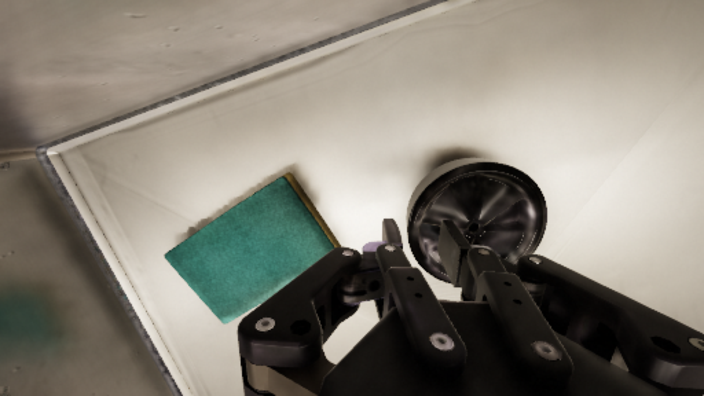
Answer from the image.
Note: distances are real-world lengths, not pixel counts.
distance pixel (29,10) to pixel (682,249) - 35.6 centimetres
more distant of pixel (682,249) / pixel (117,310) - Pixel (117,310)
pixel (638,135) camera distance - 18.8 centimetres
